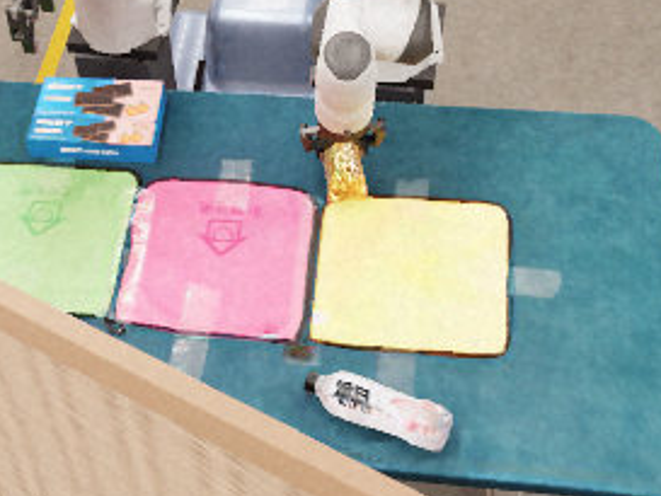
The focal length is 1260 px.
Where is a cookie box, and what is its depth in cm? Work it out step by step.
Location: (69, 141)
Edge pixels: (26, 136), (157, 142)
Size in pixels = √((157 − 26)² + (142 − 136)²) = 131 px
Actual size ≈ 22.2 cm
Depth = focal length × actual size ÷ size in pixels = 1260 × 22.2 ÷ 131 = 213.5 cm
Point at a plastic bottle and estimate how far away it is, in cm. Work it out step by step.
Location: (376, 398)
Edge pixels: (315, 384), (447, 432)
Size in pixels = √((447 − 315)² + (432 − 384)²) = 140 px
Actual size ≈ 19.6 cm
Depth = focal length × actual size ÷ size in pixels = 1260 × 19.6 ÷ 140 = 176.4 cm
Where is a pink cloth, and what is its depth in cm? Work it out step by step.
Location: (204, 272)
Edge pixels: (123, 255), (304, 269)
Size in pixels = √((304 − 123)² + (269 − 255)²) = 182 px
Actual size ≈ 28.7 cm
Depth = focal length × actual size ÷ size in pixels = 1260 × 28.7 ÷ 182 = 198.7 cm
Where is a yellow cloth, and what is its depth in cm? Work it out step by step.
Location: (364, 262)
Edge pixels: (317, 267), (505, 280)
Size in pixels = √((505 − 317)² + (280 − 267)²) = 188 px
Actual size ≈ 28.9 cm
Depth = focal length × actual size ÷ size in pixels = 1260 × 28.9 ÷ 188 = 193.7 cm
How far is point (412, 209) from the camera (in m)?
2.02
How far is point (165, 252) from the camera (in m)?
1.99
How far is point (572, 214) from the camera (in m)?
2.01
